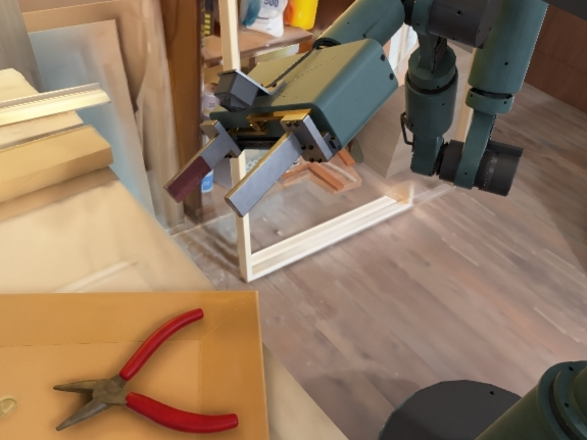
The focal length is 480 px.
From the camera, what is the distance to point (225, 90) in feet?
1.158

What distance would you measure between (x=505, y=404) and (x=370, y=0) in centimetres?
99.4

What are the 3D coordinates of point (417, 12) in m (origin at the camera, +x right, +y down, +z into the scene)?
(0.111, -0.188, 0.438)

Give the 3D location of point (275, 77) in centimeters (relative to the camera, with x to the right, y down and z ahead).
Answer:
(-1.6, -12.0, 40.2)

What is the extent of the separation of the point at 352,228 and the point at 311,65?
1470 millimetres

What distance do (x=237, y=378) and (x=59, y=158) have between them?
294mm

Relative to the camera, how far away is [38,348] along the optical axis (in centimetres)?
34.8

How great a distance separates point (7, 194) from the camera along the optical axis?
459 millimetres

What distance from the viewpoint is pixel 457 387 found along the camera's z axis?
1.111 metres

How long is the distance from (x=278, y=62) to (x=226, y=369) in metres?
0.260

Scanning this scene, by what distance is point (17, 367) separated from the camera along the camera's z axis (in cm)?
33.6

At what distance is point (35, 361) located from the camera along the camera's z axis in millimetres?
340

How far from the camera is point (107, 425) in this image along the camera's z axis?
12.47 inches

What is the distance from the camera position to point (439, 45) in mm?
492

